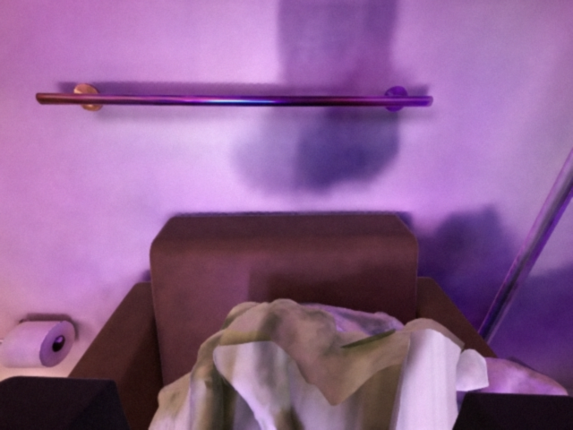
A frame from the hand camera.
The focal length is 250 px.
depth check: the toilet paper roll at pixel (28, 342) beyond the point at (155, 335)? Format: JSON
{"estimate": true}
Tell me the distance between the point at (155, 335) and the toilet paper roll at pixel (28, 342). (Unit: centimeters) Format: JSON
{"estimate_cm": 43.5}
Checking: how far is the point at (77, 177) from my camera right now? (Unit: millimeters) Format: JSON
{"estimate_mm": 574}
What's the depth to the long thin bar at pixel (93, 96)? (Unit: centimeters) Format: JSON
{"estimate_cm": 43.6}
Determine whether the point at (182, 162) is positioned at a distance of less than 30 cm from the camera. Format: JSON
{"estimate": false}
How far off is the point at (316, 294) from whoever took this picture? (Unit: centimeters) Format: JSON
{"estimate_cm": 51.7}
